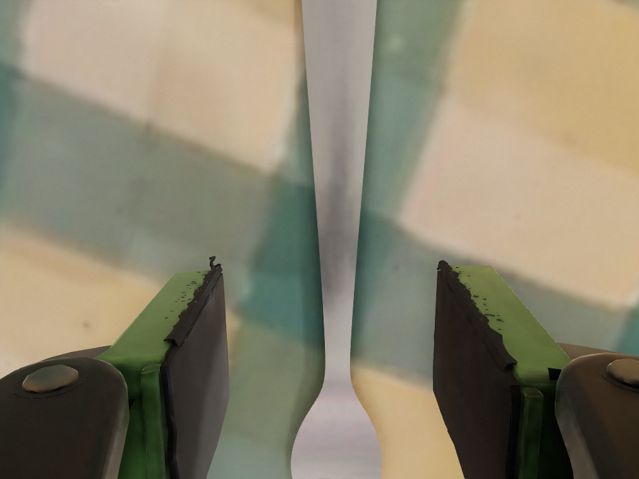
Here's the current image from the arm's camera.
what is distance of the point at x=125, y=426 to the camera 4.7 cm
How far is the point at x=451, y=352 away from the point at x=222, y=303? 3.7 cm
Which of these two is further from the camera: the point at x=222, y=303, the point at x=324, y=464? the point at x=324, y=464
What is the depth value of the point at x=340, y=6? 10.6 cm
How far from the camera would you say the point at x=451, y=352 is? 8.0 cm
